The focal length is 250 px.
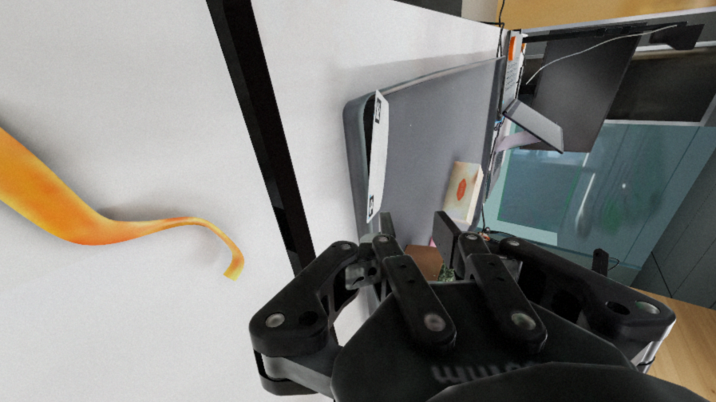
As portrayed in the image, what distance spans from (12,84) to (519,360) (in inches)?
7.53

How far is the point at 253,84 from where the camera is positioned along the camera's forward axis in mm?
180

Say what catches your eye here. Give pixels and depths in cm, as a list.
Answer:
- flat white paddle (379, 170): 26.7 cm
- cream box (461, 199): 56.5 cm
- orange strip (17, 190): 9.6 cm

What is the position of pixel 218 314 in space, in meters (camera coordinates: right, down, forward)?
(-0.098, 0.081, 0.183)

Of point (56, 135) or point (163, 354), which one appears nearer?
point (56, 135)

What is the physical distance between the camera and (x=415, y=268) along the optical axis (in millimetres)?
93

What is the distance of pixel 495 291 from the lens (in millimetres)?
79

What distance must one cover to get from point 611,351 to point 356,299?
288mm

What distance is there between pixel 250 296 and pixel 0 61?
168 mm

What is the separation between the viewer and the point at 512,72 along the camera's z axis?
980 mm

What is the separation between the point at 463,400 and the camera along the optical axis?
1.42 inches

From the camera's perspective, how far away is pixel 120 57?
0.390 feet

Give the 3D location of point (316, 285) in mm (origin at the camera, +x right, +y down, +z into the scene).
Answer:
(-15, 31, 93)

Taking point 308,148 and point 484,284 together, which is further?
point 308,148

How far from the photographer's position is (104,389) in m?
0.14

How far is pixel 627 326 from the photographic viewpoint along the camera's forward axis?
71 millimetres

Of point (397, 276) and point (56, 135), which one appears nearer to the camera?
point (397, 276)

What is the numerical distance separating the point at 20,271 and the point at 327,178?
17.3cm
